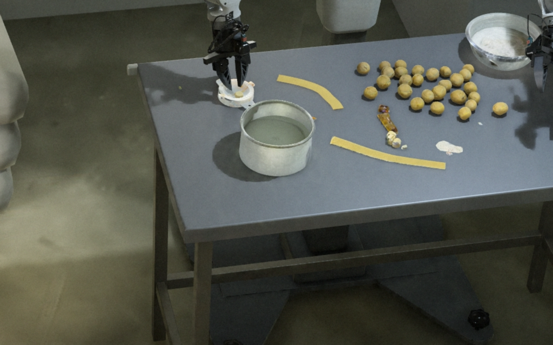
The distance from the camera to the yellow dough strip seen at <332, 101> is 14.5 feet.
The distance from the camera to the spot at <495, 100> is 14.6 feet.
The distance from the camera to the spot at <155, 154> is 15.2 feet.
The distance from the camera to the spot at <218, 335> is 16.5 feet.
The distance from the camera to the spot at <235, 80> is 14.5 feet.
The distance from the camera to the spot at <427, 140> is 14.1 feet.
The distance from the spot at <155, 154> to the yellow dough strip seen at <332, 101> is 1.7 feet.
